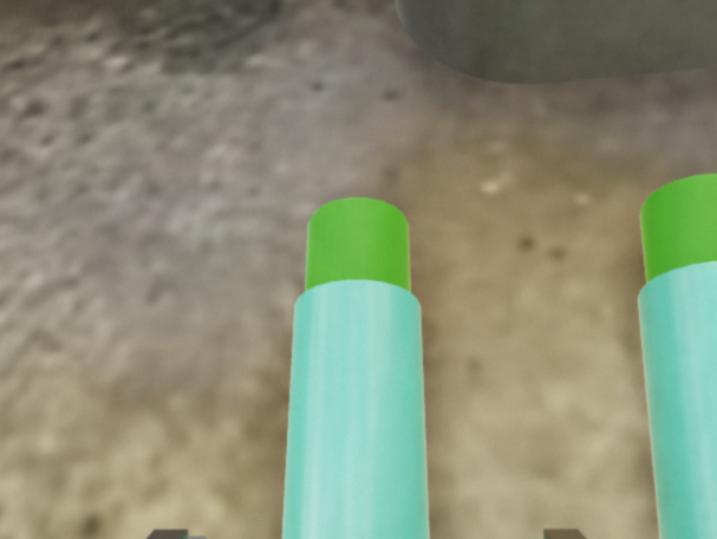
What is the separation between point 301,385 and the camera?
10.6 cm

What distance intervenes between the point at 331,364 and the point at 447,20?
71 mm

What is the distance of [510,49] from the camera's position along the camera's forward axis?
0.414 ft

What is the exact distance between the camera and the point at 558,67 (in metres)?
0.129

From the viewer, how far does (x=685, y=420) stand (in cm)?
9.6

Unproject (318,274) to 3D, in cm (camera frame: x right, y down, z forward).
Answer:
(-0.7, 0.1, 11.6)

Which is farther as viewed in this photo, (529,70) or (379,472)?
(529,70)

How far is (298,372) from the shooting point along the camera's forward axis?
10.8cm

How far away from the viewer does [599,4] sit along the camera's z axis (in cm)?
11.6

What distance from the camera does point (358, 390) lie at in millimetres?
101

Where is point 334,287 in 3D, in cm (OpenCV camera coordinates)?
(-0.4, 0.3, 11.0)

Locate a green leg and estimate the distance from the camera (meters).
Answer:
(377, 498), 0.094 meters

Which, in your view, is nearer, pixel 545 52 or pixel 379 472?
pixel 379 472

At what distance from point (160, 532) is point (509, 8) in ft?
0.335

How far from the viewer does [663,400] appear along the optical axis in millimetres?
101
